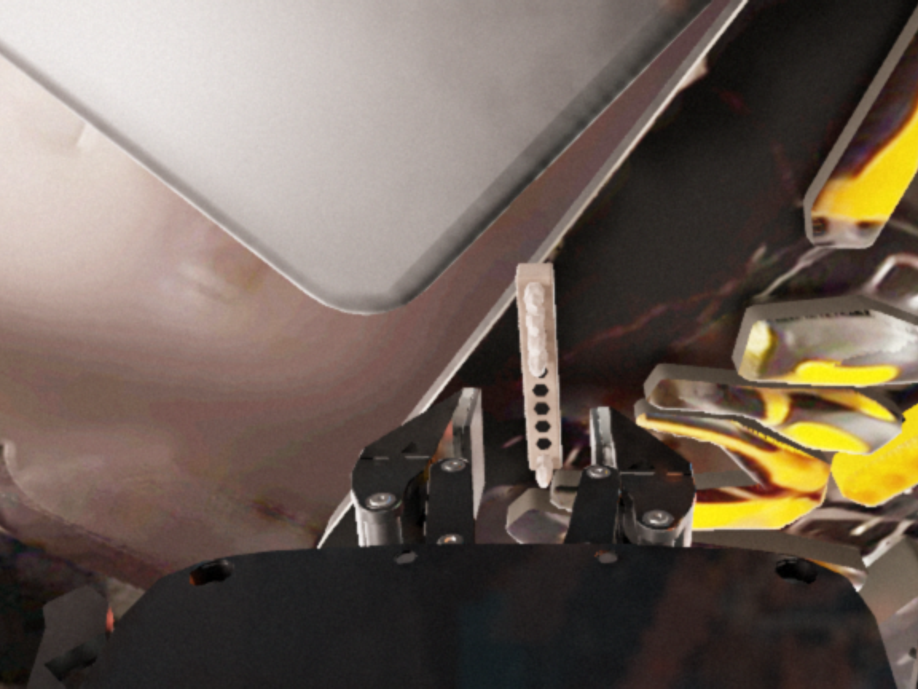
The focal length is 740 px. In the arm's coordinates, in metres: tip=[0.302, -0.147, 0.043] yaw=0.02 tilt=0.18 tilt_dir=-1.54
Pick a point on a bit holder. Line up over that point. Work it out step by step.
Bit holder: at (533, 364)
Where the gripper would land: (543, 323)
Gap right in the picture: about -0.003 m
Gap up in the picture: about -0.009 m
Picture right, in the arm's axes = (cos(yaw), sin(yaw)) = (cos(0.02), sin(0.02)) = (1.000, 0.020)
Picture up, in the arm's axes = (-sin(yaw), cos(yaw)) = (-0.020, 1.000)
Move = gap right * picture right + gap up * picture up = -0.003 * (1.000, 0.020) + (-0.009) * (-0.020, 1.000) = (-0.003, -0.009) m
Goal = tip + move = (0.302, -0.147) + (-0.003, -0.009) = (0.299, -0.156) m
Length of the move = sqrt((-0.003)^2 + (-0.009)^2) = 0.009 m
Lined up before moving (within 0.02 m)? 0.009 < 0.02, so yes
